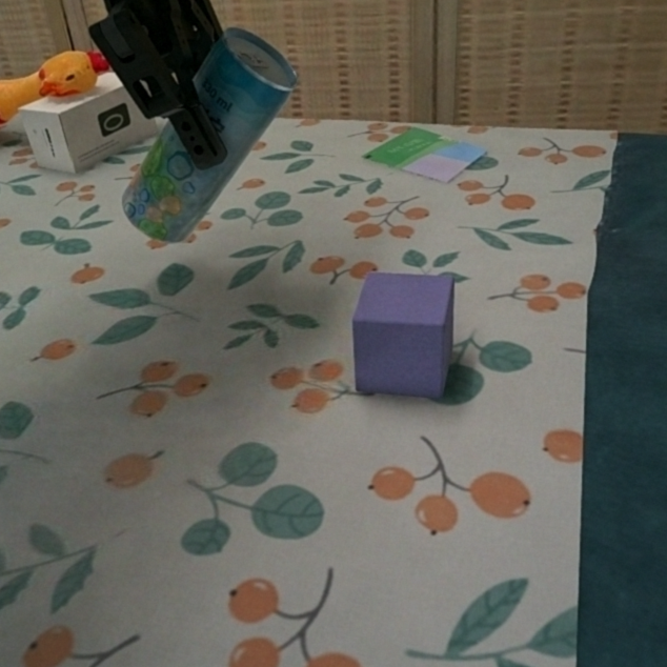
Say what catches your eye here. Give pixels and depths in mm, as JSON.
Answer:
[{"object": "purple cube", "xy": [412, 330], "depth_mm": 404}, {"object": "flat packet", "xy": [448, 152], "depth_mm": 723}, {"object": "blue drink can", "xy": [224, 81], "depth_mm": 454}]

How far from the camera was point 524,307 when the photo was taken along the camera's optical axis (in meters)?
0.50

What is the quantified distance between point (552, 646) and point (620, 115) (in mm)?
821

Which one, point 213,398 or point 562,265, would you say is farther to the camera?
point 562,265

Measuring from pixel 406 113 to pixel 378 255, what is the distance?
49.2 cm

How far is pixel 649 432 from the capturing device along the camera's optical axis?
39.4 cm

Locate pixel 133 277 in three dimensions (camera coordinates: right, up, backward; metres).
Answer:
(-0.152, 0.043, -0.571)

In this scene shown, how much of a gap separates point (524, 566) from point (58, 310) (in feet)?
1.21

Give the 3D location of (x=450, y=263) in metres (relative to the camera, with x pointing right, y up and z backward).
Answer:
(0.086, 0.052, -0.554)

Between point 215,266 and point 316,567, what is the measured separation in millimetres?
297

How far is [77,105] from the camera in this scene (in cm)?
73.8

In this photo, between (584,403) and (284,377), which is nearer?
(584,403)

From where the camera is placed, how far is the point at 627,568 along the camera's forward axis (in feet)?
1.07

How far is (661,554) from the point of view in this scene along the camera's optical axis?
1.086 feet

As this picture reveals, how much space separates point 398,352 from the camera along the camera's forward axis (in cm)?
41.5

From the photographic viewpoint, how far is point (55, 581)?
34.1cm

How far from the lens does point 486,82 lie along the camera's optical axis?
0.96 meters

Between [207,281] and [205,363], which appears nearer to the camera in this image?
[205,363]
